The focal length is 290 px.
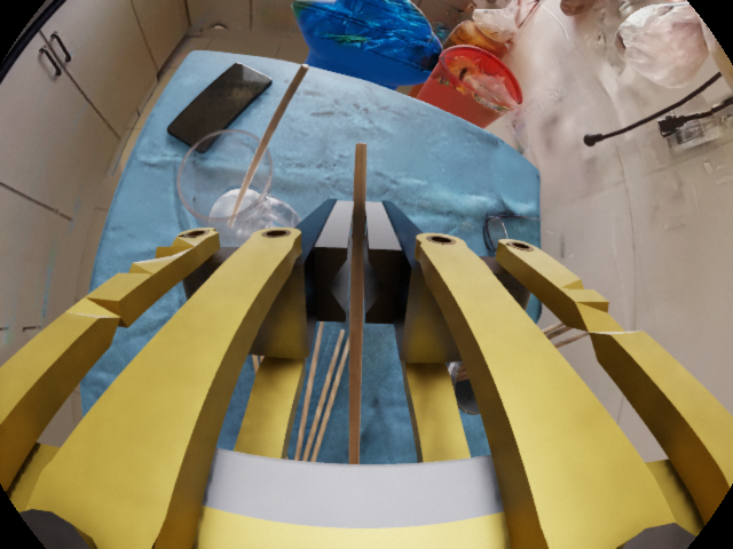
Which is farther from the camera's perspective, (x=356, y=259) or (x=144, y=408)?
(x=356, y=259)

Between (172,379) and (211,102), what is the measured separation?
457mm

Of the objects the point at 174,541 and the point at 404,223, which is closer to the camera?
the point at 174,541

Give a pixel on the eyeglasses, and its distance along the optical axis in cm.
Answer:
[496,232], 43.2 cm

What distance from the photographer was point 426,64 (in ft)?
2.285

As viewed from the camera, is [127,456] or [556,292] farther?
[556,292]

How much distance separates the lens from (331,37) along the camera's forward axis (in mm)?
635

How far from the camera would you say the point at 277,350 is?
60 mm

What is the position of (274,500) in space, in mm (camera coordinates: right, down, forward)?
(-6, 15, 15)

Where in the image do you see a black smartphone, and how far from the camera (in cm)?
[237,87], 34.3 cm

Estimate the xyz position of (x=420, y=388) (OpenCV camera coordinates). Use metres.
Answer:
(0.011, 0.023, 0.055)

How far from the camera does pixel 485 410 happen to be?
0.069ft

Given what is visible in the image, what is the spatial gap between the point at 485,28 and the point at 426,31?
30.2 centimetres

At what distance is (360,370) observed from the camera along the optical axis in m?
0.147

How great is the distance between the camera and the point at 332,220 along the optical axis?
0.298ft

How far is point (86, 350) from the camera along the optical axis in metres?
0.020

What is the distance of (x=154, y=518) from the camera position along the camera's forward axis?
0.8 centimetres

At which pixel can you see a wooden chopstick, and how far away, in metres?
(355,348), 0.143 metres

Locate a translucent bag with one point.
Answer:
(503, 33)

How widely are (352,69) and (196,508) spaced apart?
0.978 metres
